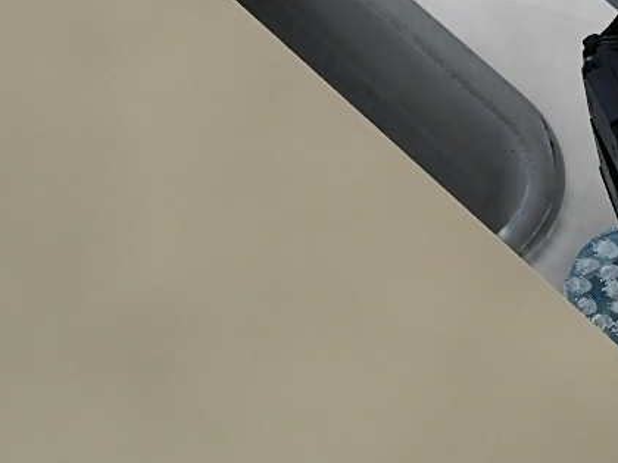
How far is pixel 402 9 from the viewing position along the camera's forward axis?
3.367ft

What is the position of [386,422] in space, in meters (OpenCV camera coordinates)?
(0.014, 0.034, 0.520)

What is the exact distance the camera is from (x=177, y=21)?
55.7 centimetres

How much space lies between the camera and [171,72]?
1.816 feet

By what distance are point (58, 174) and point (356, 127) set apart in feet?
0.188

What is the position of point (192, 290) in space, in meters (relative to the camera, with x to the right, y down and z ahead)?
(-0.022, 0.011, 0.536)

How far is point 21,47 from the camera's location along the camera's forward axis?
22.10 inches

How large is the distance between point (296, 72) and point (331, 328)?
52mm

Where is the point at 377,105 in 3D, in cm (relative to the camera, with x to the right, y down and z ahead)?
(2.6, -4.7, 109.2)

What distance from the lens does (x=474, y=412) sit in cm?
51.8

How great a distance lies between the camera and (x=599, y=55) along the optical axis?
32.44 inches

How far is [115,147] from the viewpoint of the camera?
55.0cm

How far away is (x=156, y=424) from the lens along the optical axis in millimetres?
528

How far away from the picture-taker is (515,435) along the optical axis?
1.689 ft
